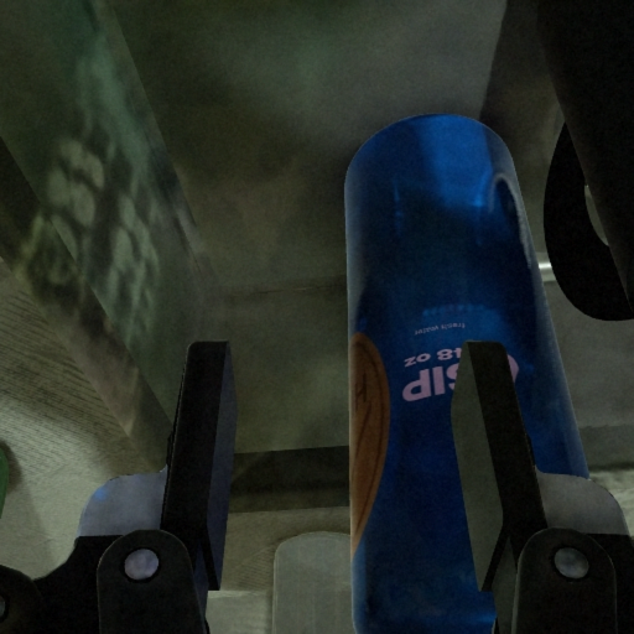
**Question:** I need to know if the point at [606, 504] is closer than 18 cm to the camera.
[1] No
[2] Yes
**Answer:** [2]

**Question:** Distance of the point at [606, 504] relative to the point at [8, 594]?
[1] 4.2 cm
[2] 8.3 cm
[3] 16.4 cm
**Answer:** [2]

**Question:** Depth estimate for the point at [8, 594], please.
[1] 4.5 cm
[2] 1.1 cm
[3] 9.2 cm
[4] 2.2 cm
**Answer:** [3]

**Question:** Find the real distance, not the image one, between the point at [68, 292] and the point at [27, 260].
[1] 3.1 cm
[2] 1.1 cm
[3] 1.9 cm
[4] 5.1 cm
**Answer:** [1]

